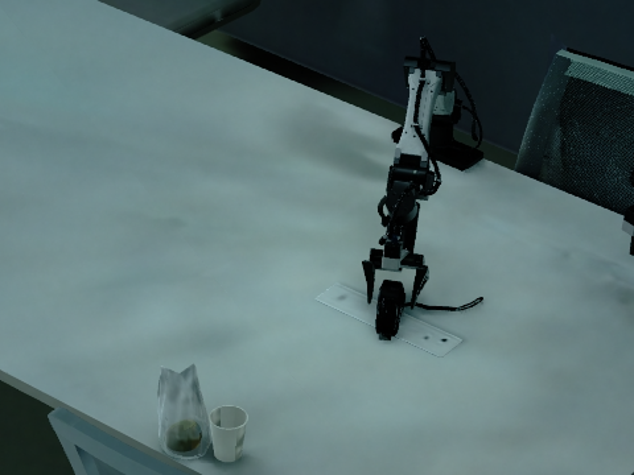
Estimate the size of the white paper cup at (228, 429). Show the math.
Actual size ≈ 9.6 cm
Opposite edges: (228, 405), (228, 461)
Size in pixels = 461 - 405 = 56 px
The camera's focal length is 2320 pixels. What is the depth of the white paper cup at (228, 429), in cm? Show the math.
Distance = focal length × actual size / size in pixels = 2320 × 9.6 / 56 = 397.7 cm
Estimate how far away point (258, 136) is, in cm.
491.1
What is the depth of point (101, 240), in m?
4.544
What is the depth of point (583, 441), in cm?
409.8
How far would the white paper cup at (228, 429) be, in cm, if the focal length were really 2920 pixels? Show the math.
Distance = focal length × actual size / size in pixels = 2920 × 9.6 / 56 = 500.6 cm
